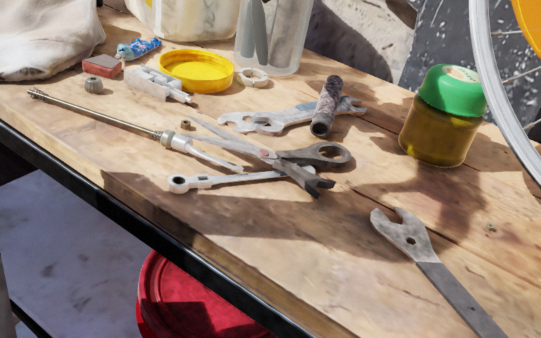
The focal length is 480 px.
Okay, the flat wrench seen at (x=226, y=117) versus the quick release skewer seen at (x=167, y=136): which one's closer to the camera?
Between the flat wrench seen at (x=226, y=117) and the quick release skewer seen at (x=167, y=136), the one that comes first in depth is the quick release skewer.
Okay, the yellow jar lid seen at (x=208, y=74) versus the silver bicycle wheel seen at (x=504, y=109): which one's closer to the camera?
Between the yellow jar lid seen at (x=208, y=74) and the silver bicycle wheel seen at (x=504, y=109), the one that comes first in depth is the silver bicycle wheel.
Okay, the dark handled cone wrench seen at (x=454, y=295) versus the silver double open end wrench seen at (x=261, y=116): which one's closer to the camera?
Between the dark handled cone wrench seen at (x=454, y=295) and the silver double open end wrench seen at (x=261, y=116), the one that comes first in depth is the dark handled cone wrench.
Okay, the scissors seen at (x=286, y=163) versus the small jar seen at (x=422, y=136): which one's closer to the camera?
Between the scissors seen at (x=286, y=163) and the small jar seen at (x=422, y=136), the one that comes first in depth is the scissors.
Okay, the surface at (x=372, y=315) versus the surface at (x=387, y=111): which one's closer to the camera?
Between the surface at (x=372, y=315) and the surface at (x=387, y=111), the one that comes first in depth is the surface at (x=372, y=315).
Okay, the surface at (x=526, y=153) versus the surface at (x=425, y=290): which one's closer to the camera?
Between the surface at (x=526, y=153) and the surface at (x=425, y=290), the one that comes first in depth is the surface at (x=425, y=290).
